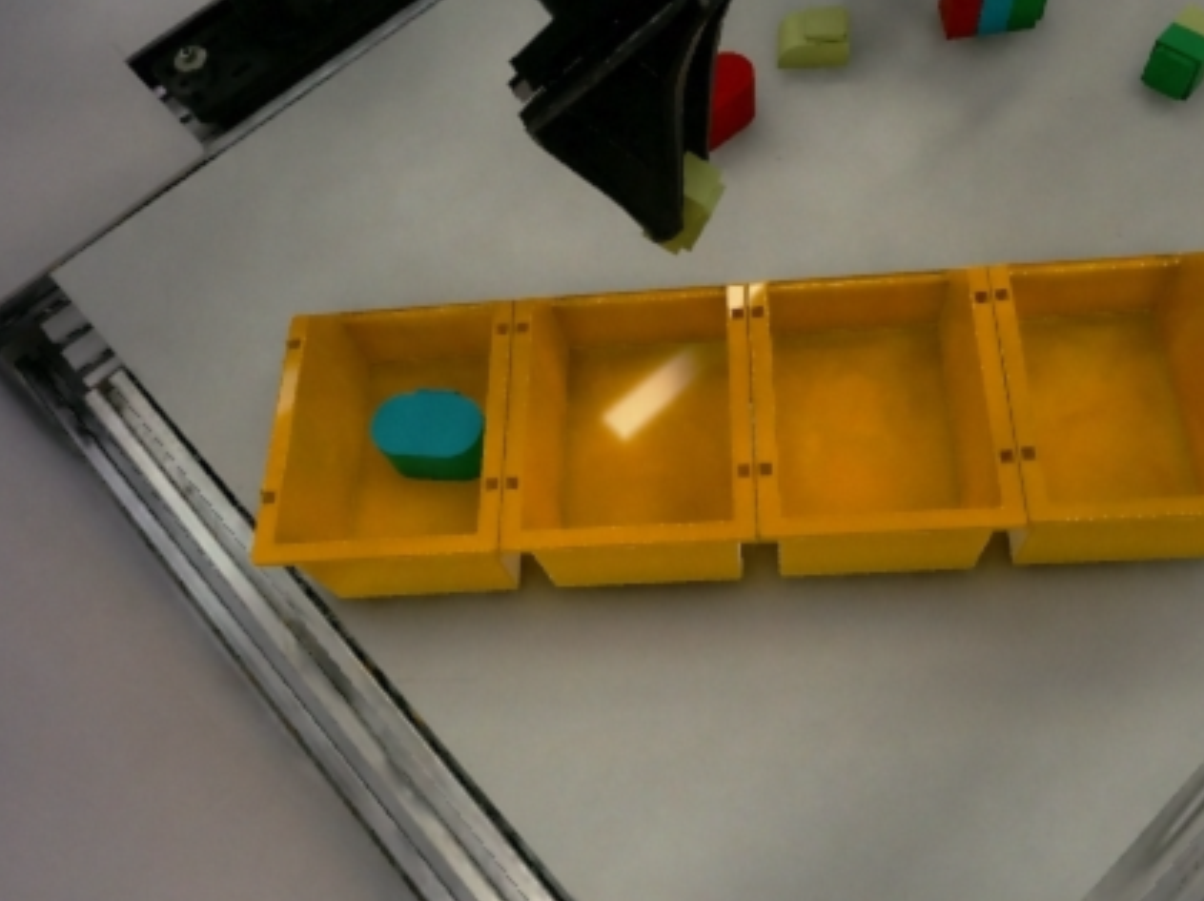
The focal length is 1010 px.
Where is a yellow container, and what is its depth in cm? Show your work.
Pixel: (910, 461)
Opposite edges: (874, 274), (893, 571)
Apparent size = √((893 − 874)² + (571 − 274)²) = 298 px
Physical size ≈ 16.3 cm
Depth = focal length × physical size ÷ apparent size = 1010 × 16.3 ÷ 298 = 55.2 cm
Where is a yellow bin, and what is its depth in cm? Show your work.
Pixel: (313, 507)
Opposite edges: (380, 309), (386, 594)
Apparent size = √((386 − 380)² + (594 − 309)²) = 285 px
Physical size ≈ 16.3 cm
Depth = focal length × physical size ÷ apparent size = 1010 × 16.3 ÷ 285 = 57.8 cm
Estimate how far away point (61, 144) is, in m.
0.712
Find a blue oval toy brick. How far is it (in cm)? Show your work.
Pixel: (433, 450)
Opposite edges: (427, 389), (427, 479)
Apparent size = 479 − 389 = 90 px
Physical size ≈ 5.1 cm
Depth = focal length × physical size ÷ apparent size = 1010 × 5.1 ÷ 90 = 57.2 cm
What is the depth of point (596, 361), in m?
0.598
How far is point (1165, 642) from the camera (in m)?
0.503
